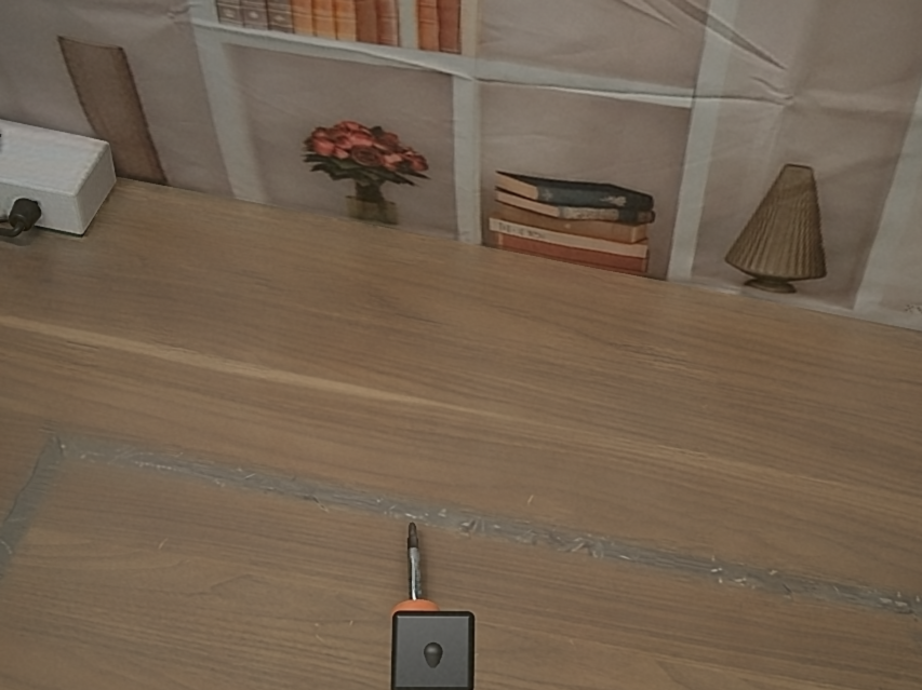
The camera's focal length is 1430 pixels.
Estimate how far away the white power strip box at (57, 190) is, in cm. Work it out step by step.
True size: about 8.4 cm
Endpoints: (57, 233), (58, 130)
Size in pixels = sqrt((58 - 57)^2 + (233 - 130)^2) = 103 px
Distance = focal length * true size / size in pixels = 1430 * 8.4 / 103 = 116.6 cm
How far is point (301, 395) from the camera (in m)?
1.061
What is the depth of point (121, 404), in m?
1.042
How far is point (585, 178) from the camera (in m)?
1.087
